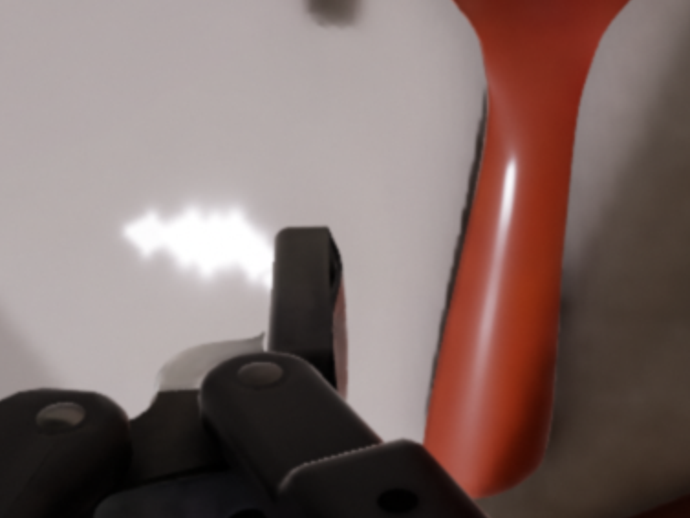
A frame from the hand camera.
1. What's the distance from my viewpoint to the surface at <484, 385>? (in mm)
~212 mm
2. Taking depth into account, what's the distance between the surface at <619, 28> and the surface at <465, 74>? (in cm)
~2.2 cm
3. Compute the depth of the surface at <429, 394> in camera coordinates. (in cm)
~22.7 cm
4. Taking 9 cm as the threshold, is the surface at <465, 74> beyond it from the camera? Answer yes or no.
yes
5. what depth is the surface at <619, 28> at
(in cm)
~17.4 cm
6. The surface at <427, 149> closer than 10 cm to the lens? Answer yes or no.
no
